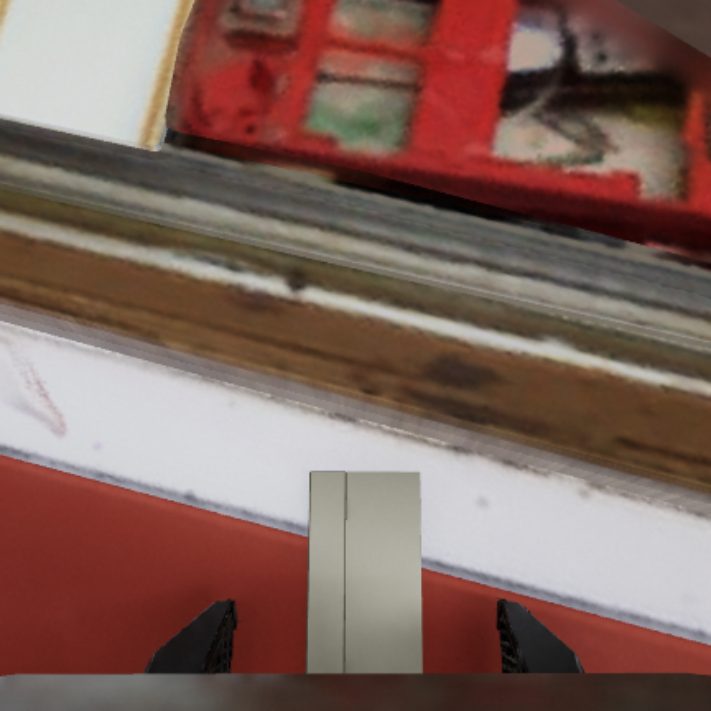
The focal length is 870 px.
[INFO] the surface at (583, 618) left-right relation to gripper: right
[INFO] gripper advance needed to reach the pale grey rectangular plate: 2 centimetres
